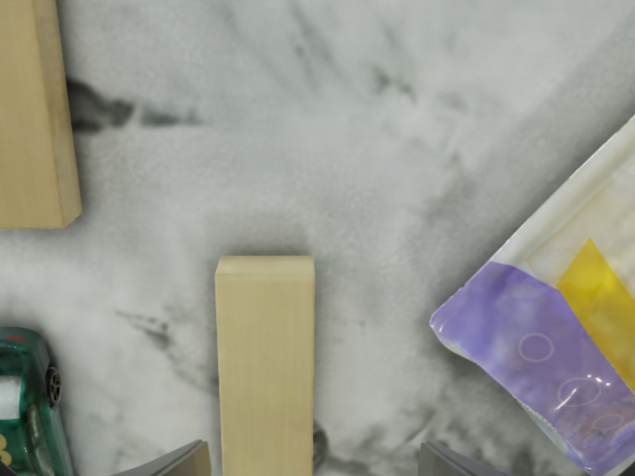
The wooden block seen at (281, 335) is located 0.03 m from the end effector's fingertips.
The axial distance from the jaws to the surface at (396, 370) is 0.03 m.
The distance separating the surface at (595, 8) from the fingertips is 0.13 m.
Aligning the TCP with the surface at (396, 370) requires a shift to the right.
